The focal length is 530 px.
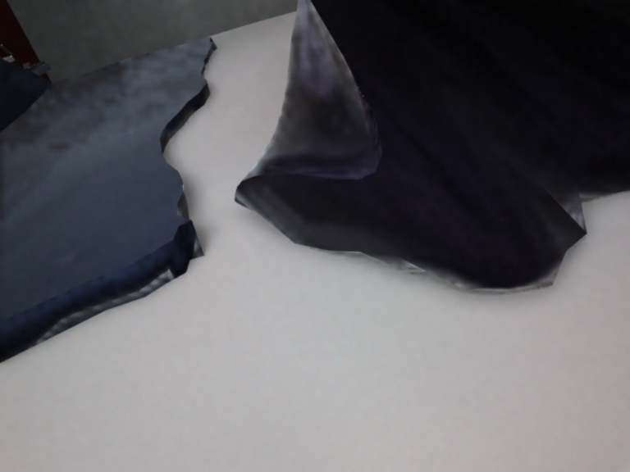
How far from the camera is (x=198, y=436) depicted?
126 mm

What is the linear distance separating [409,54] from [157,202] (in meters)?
0.133

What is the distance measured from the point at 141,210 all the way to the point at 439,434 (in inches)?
6.72

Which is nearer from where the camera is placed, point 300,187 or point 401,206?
point 401,206

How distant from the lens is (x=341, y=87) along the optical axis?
164 millimetres

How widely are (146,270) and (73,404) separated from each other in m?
0.054

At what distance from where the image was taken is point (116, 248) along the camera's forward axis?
206mm

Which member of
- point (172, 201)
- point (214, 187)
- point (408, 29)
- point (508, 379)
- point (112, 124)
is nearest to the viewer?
point (508, 379)

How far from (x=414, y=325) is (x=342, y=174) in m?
0.046

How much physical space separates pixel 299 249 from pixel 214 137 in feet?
0.548

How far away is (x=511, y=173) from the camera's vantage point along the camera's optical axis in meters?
0.141

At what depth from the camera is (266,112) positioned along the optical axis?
1.116ft

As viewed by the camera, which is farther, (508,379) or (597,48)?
(597,48)

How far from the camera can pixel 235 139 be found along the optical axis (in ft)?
1.020

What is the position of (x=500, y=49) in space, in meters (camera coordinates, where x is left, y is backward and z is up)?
(-0.055, -0.156, 0.055)

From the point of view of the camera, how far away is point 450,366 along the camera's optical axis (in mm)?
121

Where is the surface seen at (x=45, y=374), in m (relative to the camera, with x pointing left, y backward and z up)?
(0.084, -0.166, -0.043)

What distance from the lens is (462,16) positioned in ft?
0.519

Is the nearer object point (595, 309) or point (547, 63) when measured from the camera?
point (595, 309)

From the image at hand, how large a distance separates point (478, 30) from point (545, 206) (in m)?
0.057

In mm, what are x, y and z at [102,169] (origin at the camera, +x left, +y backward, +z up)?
(124, -310, 39)

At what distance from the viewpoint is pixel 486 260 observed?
12.7 centimetres

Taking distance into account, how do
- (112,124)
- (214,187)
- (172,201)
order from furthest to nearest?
(112,124) → (214,187) → (172,201)
